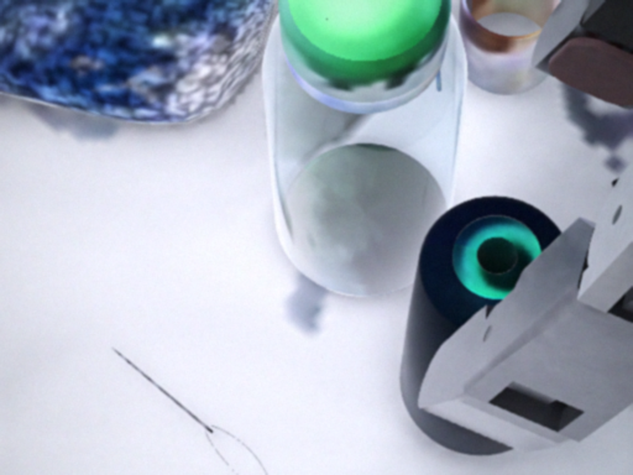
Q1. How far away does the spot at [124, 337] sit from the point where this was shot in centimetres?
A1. Approximately 77.1 centimeters

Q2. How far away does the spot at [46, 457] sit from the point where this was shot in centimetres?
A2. Approximately 75.3 centimeters

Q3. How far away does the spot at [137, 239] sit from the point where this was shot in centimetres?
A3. Approximately 78.7 centimeters

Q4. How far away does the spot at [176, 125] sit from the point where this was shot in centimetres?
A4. Approximately 80.7 centimeters

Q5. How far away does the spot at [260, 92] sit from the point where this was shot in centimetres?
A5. Approximately 81.2 centimeters

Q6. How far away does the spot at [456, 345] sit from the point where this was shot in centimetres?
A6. Approximately 59.3 centimeters

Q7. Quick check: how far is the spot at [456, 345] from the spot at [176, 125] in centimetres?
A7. Approximately 24.4 centimeters

